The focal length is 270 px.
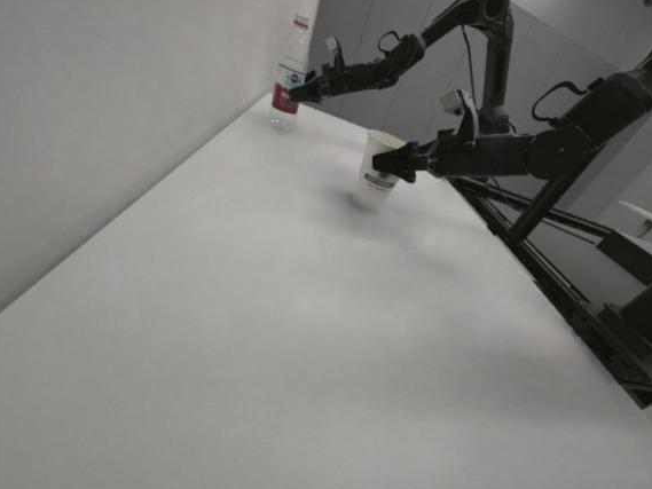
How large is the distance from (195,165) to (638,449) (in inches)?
24.41

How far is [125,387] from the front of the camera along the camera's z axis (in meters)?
0.18

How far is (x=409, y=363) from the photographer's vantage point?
0.810 ft

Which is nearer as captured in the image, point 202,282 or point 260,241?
point 202,282

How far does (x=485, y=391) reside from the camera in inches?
9.55

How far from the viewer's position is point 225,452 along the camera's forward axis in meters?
0.17

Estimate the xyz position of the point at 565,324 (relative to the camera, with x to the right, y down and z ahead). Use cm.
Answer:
(36.7, 12.2, 36.8)

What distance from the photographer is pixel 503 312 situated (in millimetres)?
350

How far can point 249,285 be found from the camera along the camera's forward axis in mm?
273

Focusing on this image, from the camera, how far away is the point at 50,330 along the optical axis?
20.2cm

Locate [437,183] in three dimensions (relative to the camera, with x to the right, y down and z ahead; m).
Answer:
(0.327, -0.174, 0.748)

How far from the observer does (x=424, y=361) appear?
9.95 inches

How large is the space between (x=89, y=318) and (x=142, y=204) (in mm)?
150

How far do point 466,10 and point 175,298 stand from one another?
757mm

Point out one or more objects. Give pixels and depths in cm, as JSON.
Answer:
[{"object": "clear water bottle", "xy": [287, 109], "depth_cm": 66.2}]

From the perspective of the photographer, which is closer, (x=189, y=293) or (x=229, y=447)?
(x=229, y=447)

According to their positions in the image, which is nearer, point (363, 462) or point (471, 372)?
point (363, 462)

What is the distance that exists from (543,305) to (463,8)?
2.059ft
